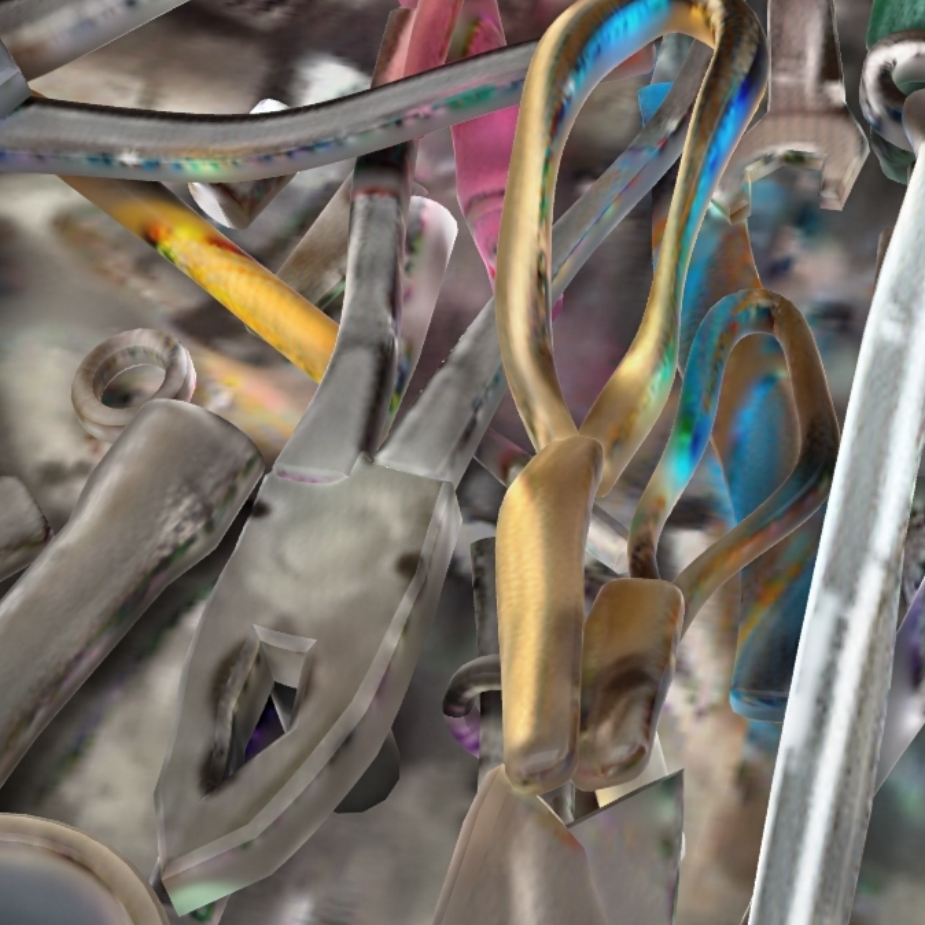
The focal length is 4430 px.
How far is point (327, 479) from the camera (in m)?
0.608
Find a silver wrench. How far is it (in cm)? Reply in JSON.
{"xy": [910, 314], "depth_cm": 59.7}
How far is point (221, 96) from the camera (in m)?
0.704
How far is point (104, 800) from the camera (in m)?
0.624
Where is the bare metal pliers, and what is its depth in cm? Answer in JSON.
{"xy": [308, 625], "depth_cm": 59.1}
